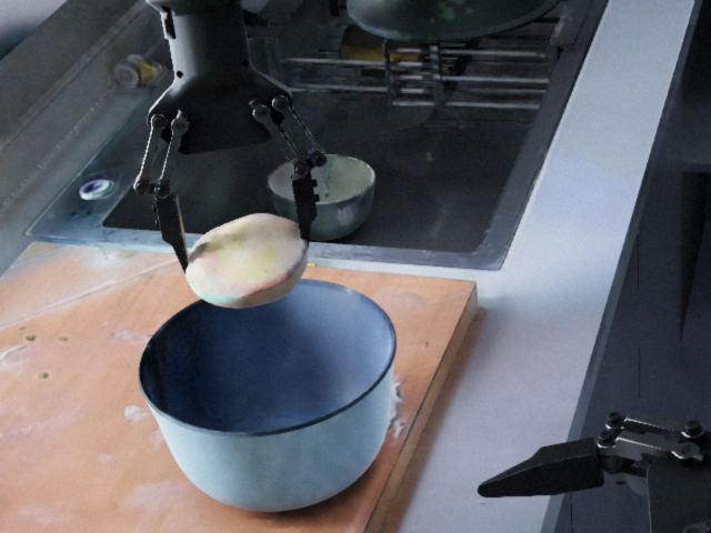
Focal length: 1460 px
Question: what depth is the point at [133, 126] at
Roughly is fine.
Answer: Its depth is about 59 inches.

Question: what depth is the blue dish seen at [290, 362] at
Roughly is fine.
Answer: Its depth is about 41 inches.

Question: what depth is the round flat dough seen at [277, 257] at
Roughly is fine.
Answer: Its depth is about 37 inches.

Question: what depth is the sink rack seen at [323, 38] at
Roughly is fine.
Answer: Its depth is about 70 inches.

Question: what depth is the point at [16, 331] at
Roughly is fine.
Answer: Its depth is about 46 inches.

